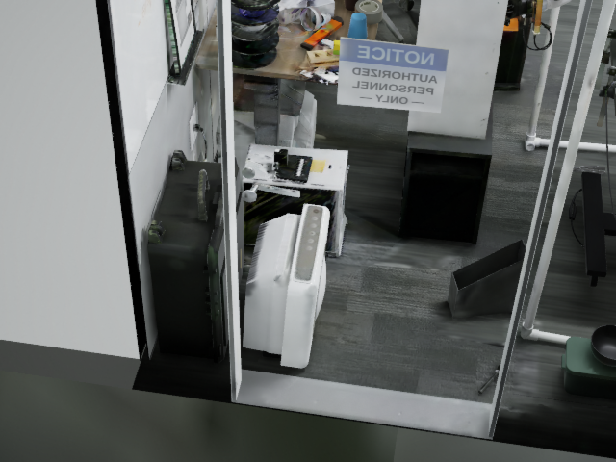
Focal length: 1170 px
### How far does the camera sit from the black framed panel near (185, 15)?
approximately 3.97 m

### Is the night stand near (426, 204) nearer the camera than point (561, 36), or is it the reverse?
the night stand near (426, 204)

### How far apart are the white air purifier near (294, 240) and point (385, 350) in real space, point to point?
approximately 0.57 m

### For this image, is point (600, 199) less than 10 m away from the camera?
yes

